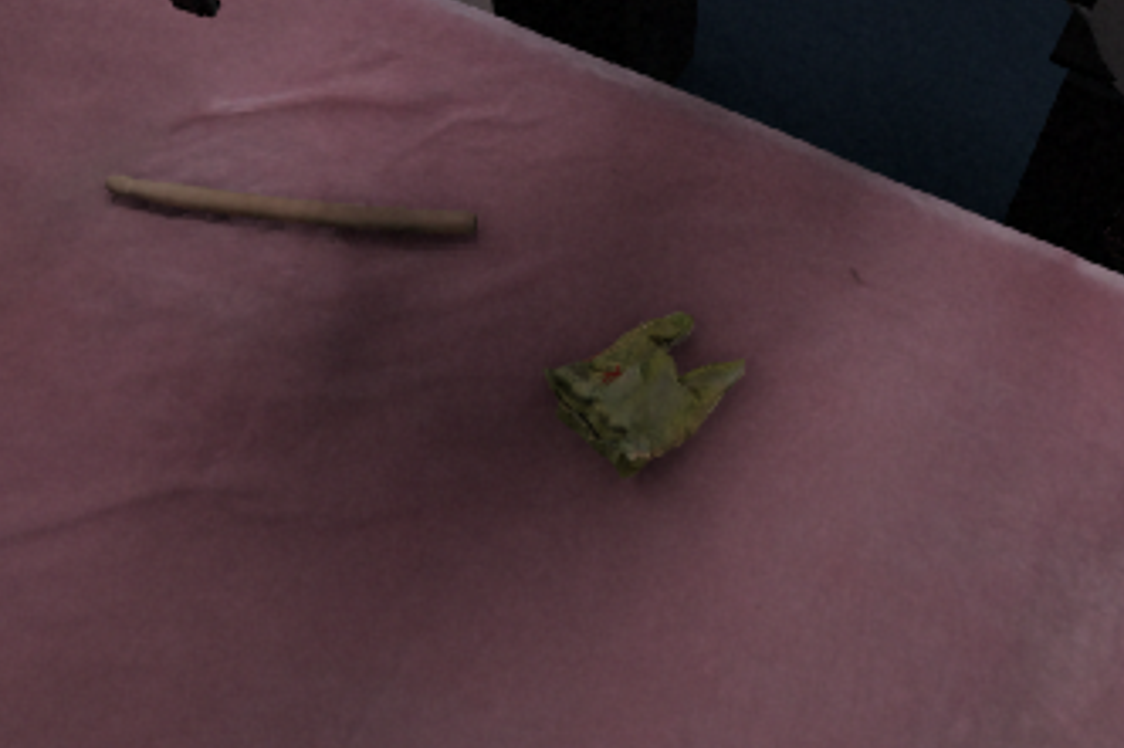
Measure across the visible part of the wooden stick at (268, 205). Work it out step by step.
Actual span ≈ 24.3 cm
Endpoints: (104, 189), (477, 226)
Span in the image = √((477 - 104)² + (226 - 189)²) = 375 px
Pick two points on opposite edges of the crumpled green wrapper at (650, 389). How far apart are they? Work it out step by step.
Actual span ≈ 7.5 cm
Endpoints: (618, 339), (683, 439)
Span in the image = √((683 - 618)² + (439 - 339)²) = 119 px
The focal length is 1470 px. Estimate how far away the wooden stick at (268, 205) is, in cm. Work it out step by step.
Distance = focal length × actual span / span in the image = 1470 × 24.3 / 375 = 95.3 cm
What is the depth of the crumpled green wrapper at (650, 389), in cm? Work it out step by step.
Distance = focal length × actual span / span in the image = 1470 × 7.5 / 119 = 92.6 cm
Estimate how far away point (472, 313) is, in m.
0.932
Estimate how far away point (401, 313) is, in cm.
93.0
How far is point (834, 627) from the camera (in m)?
0.845
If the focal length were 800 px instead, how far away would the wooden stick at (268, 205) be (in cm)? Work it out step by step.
Distance = focal length × actual span / span in the image = 800 × 24.3 / 375 = 51.8 cm
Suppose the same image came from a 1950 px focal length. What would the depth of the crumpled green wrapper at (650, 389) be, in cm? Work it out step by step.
Distance = focal length × actual span / span in the image = 1950 × 7.5 / 119 = 122.9 cm
